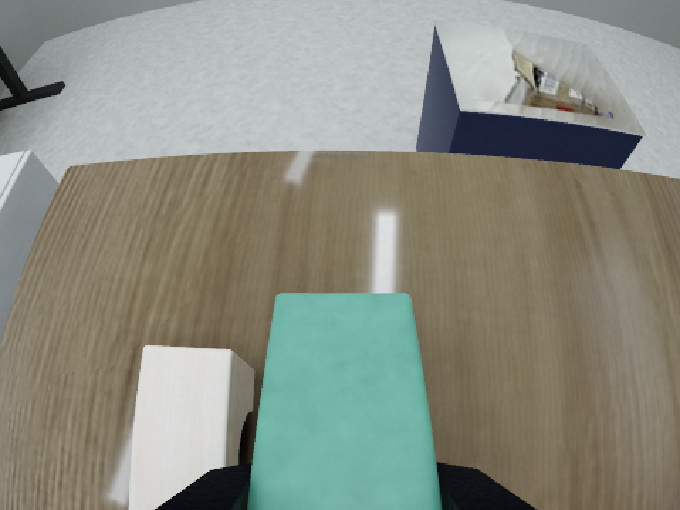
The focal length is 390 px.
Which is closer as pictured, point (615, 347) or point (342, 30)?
point (615, 347)

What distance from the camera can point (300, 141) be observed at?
1.208 m

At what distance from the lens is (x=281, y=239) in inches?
5.98

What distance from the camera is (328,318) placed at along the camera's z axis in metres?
0.074

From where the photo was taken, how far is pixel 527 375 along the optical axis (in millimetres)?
122

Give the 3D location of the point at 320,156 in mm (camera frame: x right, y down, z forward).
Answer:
(-9, -45, 172)

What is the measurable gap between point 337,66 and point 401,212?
4.770 ft

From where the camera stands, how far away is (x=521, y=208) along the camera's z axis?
15.6cm

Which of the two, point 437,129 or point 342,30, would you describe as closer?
point 437,129

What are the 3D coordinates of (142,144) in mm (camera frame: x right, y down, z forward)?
(-722, -403, 1250)

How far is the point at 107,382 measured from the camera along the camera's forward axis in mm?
124

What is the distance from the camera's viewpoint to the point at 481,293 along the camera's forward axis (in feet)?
0.452

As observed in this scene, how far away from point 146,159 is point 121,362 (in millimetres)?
104

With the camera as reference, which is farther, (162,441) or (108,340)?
(108,340)

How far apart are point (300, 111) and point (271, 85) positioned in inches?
8.09

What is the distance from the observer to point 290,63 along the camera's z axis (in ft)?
4.713

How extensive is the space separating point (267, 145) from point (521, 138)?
31.67 inches
